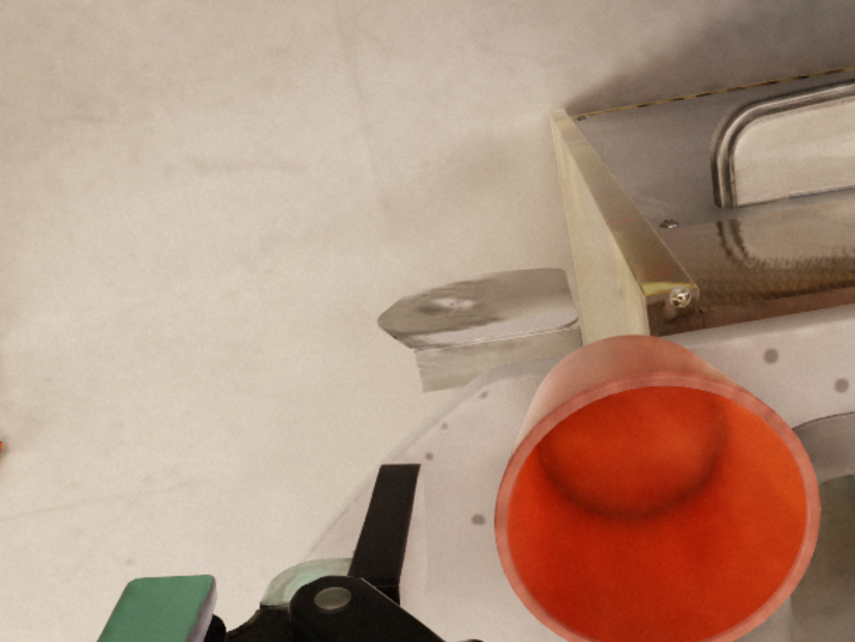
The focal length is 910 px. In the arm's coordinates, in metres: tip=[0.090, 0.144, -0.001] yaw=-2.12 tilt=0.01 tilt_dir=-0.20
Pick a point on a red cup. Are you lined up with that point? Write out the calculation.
Red cup: at (668, 528)
Going straight down, the gripper lands at: (634, 407)
Offset right in the picture: about 0.007 m
Offset up in the picture: about -0.026 m
Picture right, in the arm's axes = (cos(yaw), sin(yaw)) = (cos(-2.12), sin(-2.12)) = (-0.522, -0.853)
Picture up, in the arm's axes = (-sin(yaw), cos(yaw)) = (0.853, -0.522)
Move = offset right * picture right + offset up * picture up = 0.007 * (-0.522, -0.853) + (-0.026) * (0.853, -0.522) = (-0.026, 0.008) m
Goal = tip + move = (0.090, 0.144) + (-0.026, 0.008) = (0.064, 0.152) m
Length of the move = sqrt((-0.026)^2 + 0.008^2) = 0.027 m
Lined up (within 0.02 m)? 0.027 >= 0.02, so no
